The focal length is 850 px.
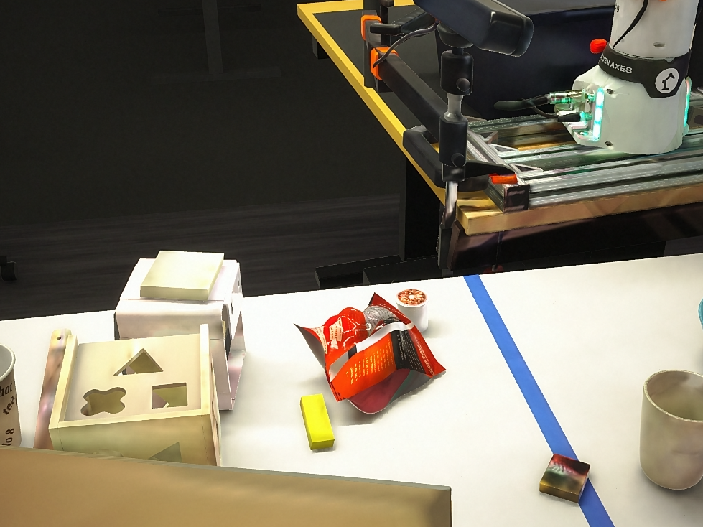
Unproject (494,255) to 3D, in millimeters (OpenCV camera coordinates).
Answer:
(213, -11, 1260)

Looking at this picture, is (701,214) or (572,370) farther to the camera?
(701,214)

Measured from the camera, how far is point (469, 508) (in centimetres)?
84.2

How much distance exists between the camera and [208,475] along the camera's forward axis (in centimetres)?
68.8

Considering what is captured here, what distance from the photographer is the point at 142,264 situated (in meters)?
0.981

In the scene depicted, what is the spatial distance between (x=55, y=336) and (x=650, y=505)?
733 millimetres

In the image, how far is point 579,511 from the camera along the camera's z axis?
0.837m

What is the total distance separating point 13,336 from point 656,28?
0.956m

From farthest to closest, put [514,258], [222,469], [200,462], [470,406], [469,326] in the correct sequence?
[514,258] → [469,326] → [470,406] → [200,462] → [222,469]

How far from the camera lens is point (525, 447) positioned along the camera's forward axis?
0.915 meters

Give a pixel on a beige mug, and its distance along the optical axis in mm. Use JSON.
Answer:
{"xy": [671, 411], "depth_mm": 884}

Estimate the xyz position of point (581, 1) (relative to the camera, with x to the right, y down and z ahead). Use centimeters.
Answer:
(39.7, -45.2, 146.0)

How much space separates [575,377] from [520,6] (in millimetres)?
714

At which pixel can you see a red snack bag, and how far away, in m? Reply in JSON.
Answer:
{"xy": [365, 369], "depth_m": 0.963}

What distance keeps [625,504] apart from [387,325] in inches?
12.64

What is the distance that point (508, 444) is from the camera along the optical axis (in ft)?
3.016

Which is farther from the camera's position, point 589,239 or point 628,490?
point 589,239

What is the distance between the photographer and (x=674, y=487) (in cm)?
85.3

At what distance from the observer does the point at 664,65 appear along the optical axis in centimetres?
118.2
